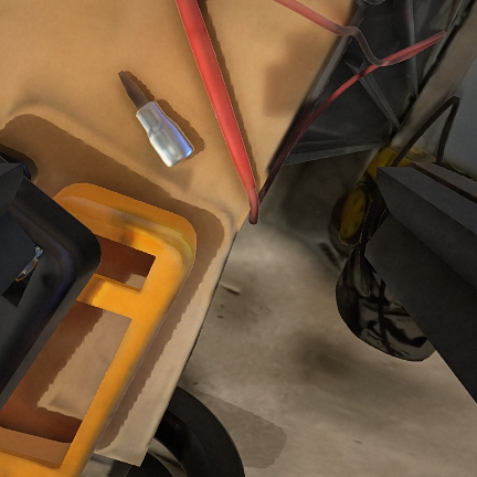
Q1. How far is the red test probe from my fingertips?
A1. about 12 centimeters

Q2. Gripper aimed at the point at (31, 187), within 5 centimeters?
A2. no

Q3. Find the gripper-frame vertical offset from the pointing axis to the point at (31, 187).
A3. down: 2 centimeters

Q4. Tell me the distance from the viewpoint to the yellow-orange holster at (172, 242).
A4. about 22 centimeters

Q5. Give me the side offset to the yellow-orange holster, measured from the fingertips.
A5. left: 2 centimeters

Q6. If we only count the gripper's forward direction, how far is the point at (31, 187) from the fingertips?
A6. about 9 centimeters

